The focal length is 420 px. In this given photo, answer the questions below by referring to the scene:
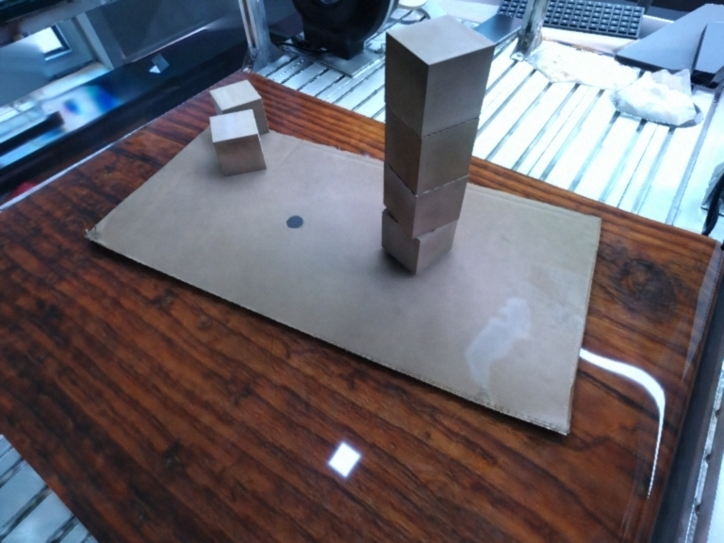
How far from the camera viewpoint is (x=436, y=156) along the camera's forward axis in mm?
358

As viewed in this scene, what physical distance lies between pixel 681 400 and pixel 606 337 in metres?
0.08

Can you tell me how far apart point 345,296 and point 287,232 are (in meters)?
0.12

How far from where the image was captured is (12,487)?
0.36 meters

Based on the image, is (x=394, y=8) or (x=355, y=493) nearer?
(x=355, y=493)

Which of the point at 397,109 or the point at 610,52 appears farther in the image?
the point at 610,52

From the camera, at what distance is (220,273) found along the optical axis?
19.12 inches

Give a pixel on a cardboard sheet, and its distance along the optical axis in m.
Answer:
(501, 271), 0.476 m

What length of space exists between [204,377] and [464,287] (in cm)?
28.9

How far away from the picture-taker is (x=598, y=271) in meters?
0.48

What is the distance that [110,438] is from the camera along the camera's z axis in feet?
1.26

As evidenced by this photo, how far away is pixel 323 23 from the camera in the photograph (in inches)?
30.09

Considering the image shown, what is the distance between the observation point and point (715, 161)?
59.1 centimetres

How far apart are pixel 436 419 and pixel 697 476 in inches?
7.72

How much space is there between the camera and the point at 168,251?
50.6 centimetres

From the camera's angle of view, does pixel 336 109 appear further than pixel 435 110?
Yes

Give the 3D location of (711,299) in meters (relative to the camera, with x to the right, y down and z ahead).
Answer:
(0.378, 0.030, 0.454)

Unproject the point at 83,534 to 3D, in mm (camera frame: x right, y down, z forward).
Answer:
(-226, 214, 340)

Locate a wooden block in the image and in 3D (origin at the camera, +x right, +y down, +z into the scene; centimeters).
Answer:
[231,147], at (-17.3, -16.4, 55.4)
